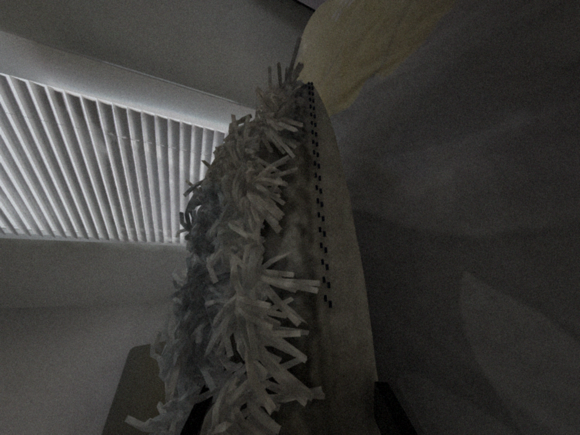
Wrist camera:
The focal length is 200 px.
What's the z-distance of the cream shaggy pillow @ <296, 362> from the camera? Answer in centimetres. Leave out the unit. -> 10
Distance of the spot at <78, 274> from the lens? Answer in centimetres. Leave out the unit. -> 139
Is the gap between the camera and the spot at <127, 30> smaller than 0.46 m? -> no
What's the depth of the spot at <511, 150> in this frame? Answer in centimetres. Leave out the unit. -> 11
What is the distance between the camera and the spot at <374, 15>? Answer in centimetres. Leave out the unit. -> 22
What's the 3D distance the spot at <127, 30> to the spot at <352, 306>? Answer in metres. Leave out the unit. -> 1.06
